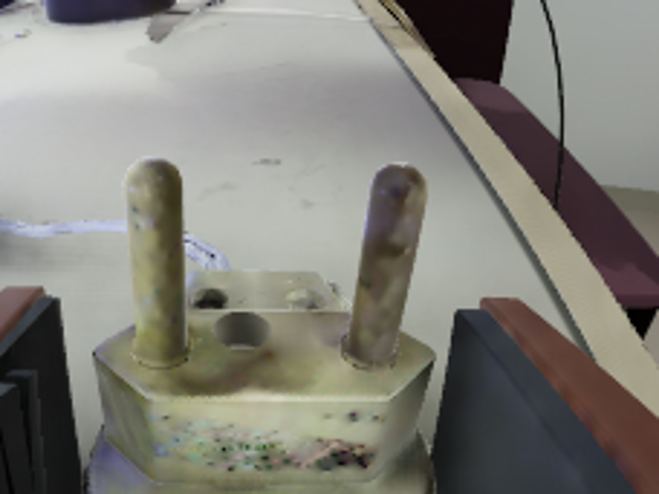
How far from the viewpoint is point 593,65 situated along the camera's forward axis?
5.220 feet

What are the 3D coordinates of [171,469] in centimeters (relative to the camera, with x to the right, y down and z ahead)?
(-1.5, 2.1, 5.7)

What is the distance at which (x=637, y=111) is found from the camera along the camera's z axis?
1.676 meters

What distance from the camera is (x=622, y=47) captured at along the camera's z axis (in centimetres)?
156.8

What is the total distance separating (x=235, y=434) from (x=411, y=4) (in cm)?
108.2

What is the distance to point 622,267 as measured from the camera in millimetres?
645

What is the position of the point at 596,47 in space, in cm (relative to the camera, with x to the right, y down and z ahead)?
(70.8, -53.3, 156.4)

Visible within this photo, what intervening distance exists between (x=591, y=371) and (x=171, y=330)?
0.035 m

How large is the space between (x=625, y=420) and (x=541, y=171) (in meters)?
0.825

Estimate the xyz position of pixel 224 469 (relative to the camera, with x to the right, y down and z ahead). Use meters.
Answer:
(-0.010, 0.021, 0.058)

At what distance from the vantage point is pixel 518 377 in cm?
4.7

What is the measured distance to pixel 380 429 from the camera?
57mm

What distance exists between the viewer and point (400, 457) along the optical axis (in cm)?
6.4

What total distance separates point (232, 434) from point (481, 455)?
22 mm

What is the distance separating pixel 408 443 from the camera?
66 mm

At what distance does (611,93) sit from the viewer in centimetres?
164.1
